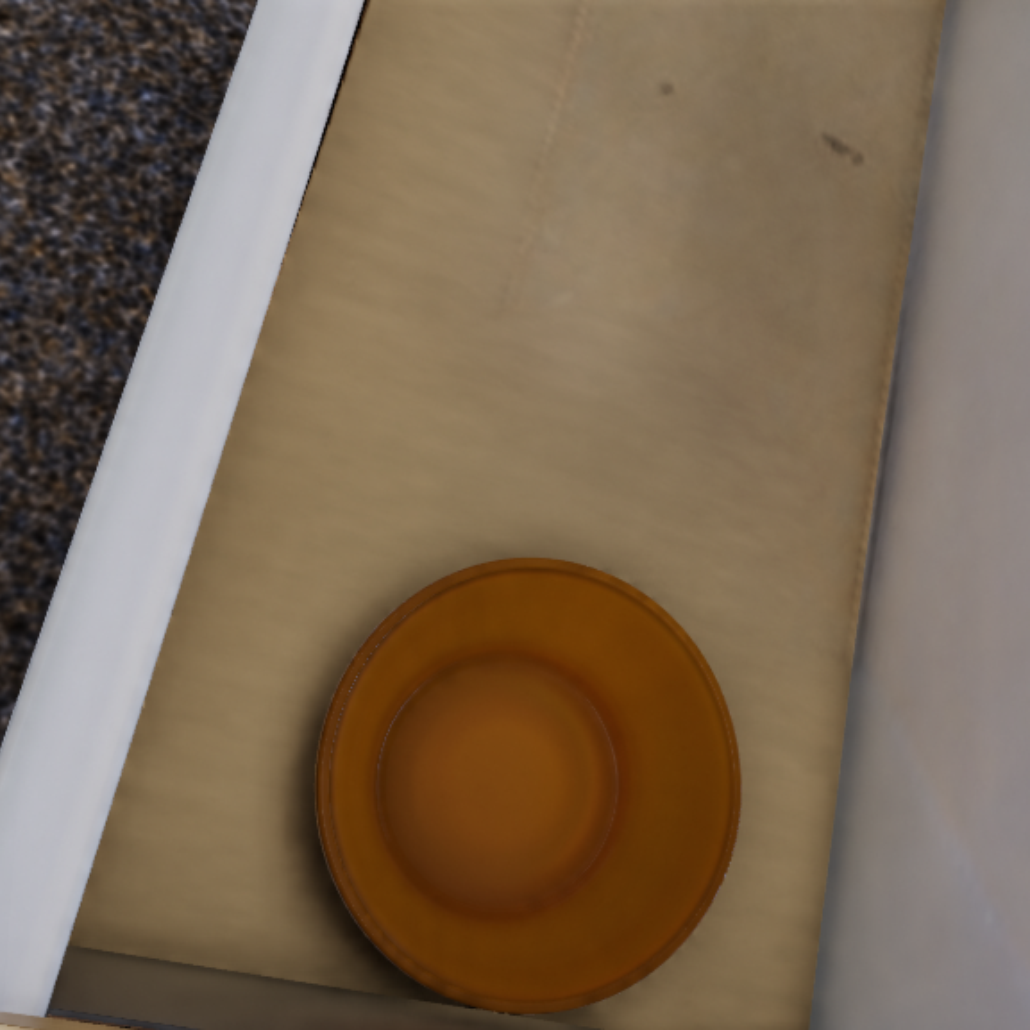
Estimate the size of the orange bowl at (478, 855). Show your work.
Actual size ≈ 7.9 cm
Edge pixels: (528, 557), (528, 1013)
Size in pixels = 1013 − 557 = 456 px
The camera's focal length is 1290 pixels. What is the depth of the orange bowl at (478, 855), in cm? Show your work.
Depth = focal length × actual size ÷ size in pixels = 1290 × 7.9 ÷ 456 = 22.3 cm
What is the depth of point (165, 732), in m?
0.23
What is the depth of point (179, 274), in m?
0.17
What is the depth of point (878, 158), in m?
0.33
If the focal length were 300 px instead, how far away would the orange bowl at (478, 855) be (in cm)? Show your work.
Depth = focal length × actual size ÷ size in pixels = 300 × 7.9 ÷ 456 = 5.2 cm
